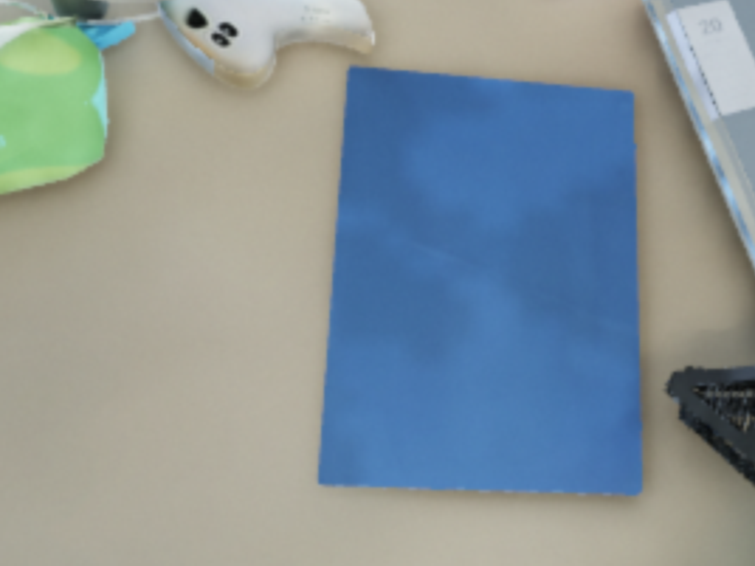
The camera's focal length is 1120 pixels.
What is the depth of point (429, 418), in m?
0.781
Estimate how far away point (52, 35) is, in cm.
74.6
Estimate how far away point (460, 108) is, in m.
0.861
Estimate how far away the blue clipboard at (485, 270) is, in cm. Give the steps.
Actual size ≈ 31.0 cm
Opposite edges: (479, 489), (491, 79)
Size in pixels = √((491 - 479)² + (489 - 79)²) = 410 px
Depth = focal length × actual size / size in pixels = 1120 × 31.0 / 410 = 84.7 cm
